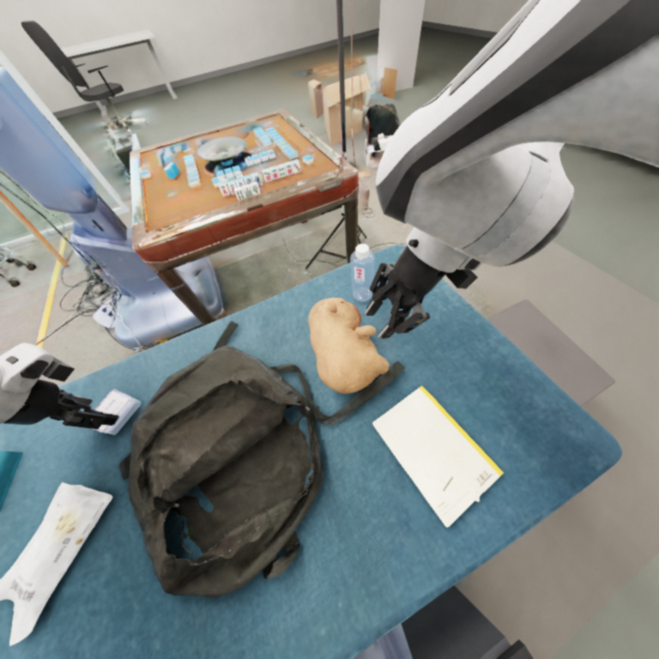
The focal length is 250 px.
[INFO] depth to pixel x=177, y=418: 44.6 cm
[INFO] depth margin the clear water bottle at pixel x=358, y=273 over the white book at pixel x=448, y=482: 14.0 cm
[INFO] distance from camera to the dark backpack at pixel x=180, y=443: 43.7 cm
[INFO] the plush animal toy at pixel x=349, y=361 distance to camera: 48.0 cm
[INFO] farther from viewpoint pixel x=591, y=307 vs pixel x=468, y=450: pixel x=591, y=307
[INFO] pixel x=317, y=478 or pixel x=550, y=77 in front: pixel x=550, y=77
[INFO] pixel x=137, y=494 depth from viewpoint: 48.2 cm
